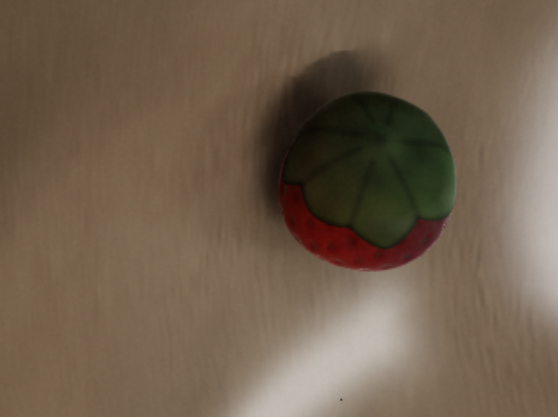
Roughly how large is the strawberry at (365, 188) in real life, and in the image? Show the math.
True span: about 3.2 cm
Endpoints: (340, 266), (397, 96)
Span in the image = sqrt((397 - 340)^2 + (266 - 96)^2) = 179 px
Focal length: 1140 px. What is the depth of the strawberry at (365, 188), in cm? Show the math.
Depth = focal length * true span / span in the image = 1140 * 3.2 / 179 = 20.4 cm
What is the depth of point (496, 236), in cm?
26.0
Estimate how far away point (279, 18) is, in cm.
19.6
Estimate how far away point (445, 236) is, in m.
0.254
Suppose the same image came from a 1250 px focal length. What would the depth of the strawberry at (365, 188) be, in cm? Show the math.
Depth = focal length * true span / span in the image = 1250 * 3.2 / 179 = 22.3 cm
